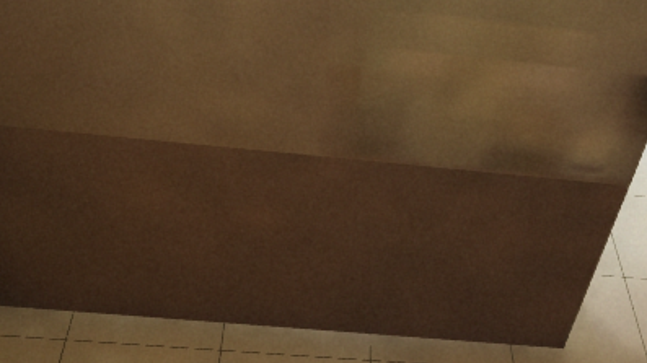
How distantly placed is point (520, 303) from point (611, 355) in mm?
383

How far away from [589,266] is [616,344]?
16.43 inches

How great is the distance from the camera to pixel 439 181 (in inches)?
98.01

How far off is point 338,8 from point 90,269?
1.094 metres

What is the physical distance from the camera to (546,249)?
2637mm

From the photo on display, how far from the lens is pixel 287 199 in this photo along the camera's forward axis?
254.7cm

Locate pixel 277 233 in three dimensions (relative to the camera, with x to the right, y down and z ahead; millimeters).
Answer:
(-124, 143, 2629)

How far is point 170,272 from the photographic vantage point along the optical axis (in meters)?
2.740

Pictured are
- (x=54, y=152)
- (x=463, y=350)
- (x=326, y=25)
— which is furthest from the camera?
(x=463, y=350)

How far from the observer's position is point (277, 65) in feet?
7.473

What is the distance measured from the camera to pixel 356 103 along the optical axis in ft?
7.672

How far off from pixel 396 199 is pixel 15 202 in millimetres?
1002

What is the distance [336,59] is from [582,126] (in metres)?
0.638

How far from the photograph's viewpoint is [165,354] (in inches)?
108.90

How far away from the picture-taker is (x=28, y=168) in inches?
98.73

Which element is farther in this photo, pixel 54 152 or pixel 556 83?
pixel 54 152

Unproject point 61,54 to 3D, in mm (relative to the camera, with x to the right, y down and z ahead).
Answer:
(-603, -292, 2281)

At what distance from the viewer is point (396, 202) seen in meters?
2.542

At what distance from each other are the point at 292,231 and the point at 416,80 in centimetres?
59.0

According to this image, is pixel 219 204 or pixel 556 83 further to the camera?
pixel 219 204

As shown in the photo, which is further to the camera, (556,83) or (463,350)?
(463,350)

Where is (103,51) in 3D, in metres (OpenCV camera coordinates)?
(-0.505, -0.299, 2.271)

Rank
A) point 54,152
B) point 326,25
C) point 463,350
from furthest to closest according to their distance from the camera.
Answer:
1. point 463,350
2. point 54,152
3. point 326,25
